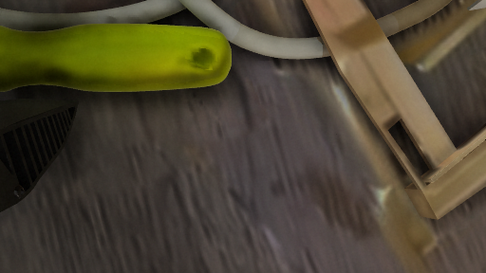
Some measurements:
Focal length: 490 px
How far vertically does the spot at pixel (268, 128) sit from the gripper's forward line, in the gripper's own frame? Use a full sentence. In the wrist camera image, the vertical offset of the spot at pixel (268, 128) from the gripper's pointing line is 1.3 inches down.
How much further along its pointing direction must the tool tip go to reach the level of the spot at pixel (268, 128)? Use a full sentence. Projected onto the approach axis, the distance from the fingertips to the spot at pixel (268, 128) comes to 1.4 inches.
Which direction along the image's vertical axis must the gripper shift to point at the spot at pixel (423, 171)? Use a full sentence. In my own camera frame, to point at the spot at pixel (423, 171) I have to go down.
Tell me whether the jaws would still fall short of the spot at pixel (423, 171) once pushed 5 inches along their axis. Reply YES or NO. NO
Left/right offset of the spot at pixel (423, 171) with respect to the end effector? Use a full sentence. The TCP must translate sideways to align with the spot at pixel (423, 171), by 5.8 inches right.
